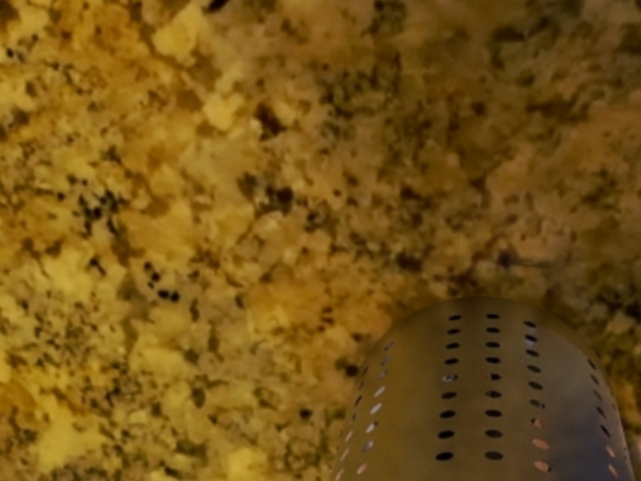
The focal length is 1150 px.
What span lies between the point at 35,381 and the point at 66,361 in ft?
0.065

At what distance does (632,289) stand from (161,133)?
8.35 inches

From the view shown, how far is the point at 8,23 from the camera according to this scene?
0.491m

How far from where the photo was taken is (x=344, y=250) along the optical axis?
0.500 m

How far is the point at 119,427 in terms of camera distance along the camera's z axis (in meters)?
0.543

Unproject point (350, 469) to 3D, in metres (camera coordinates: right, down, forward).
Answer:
(0.010, 0.078, 0.390)

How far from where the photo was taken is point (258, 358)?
52.2 centimetres

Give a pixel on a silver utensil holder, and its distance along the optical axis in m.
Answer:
(398, 441), 0.382 m

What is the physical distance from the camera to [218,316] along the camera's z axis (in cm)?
51.8

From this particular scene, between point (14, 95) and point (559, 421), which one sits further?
point (14, 95)

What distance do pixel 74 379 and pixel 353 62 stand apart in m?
0.200

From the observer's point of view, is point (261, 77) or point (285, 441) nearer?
point (261, 77)

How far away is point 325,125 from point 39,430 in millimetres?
207

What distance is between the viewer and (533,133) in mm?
474

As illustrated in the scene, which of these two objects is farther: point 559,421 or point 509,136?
point 509,136

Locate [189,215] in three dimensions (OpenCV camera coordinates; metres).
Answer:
(-0.058, -0.011, 0.505)

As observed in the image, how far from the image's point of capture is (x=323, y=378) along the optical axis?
0.520 m

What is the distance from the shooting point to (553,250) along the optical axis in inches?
19.19
